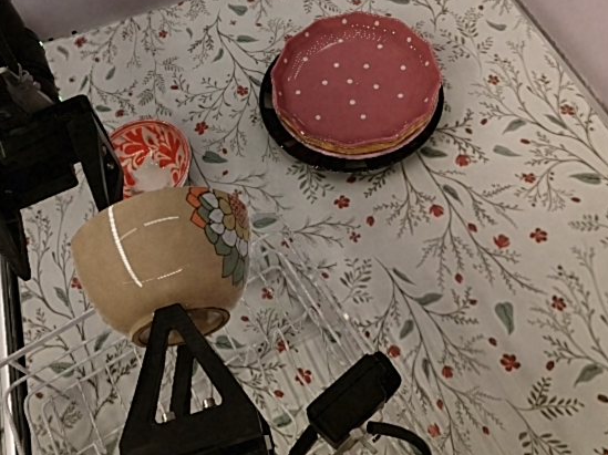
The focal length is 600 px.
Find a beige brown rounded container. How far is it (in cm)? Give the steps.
Pixel: (127, 249)
Opposite edges: (78, 280), (252, 251)
Size in pixels = √((252 - 78)² + (280 - 251)²) = 176 px
Actual size ≈ 10.6 cm
Distance = focal length × actual size / size in pixels = 600 × 10.6 / 176 = 36.1 cm
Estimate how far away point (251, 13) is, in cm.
86.7
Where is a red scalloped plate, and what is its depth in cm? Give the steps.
Pixel: (379, 81)
Opposite edges: (273, 94), (437, 65)
Size in pixels = √((437 - 273)² + (94 - 65)²) = 167 px
Actual size ≈ 19.4 cm
Distance = focal length × actual size / size in pixels = 600 × 19.4 / 167 = 69.7 cm
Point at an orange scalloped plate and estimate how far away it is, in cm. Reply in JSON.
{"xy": [326, 146], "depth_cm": 67.7}
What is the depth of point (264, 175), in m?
0.724
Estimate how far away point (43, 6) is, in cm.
90.5
